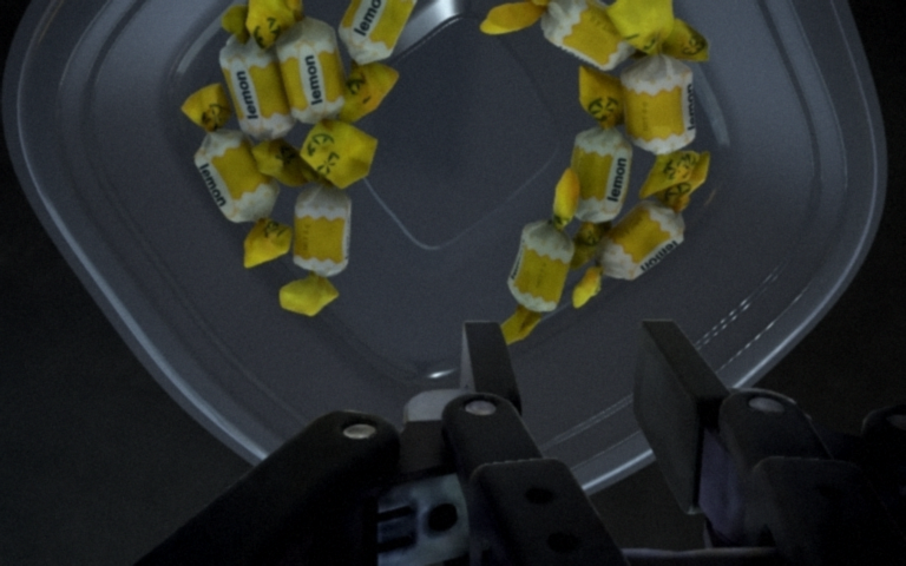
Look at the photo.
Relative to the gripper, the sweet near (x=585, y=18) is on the right.
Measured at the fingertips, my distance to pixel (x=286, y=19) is 113 mm.
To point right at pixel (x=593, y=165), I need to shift 18 mm to the right and 28 mm up.
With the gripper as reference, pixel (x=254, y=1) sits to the left.
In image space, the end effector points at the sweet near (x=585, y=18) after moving up.
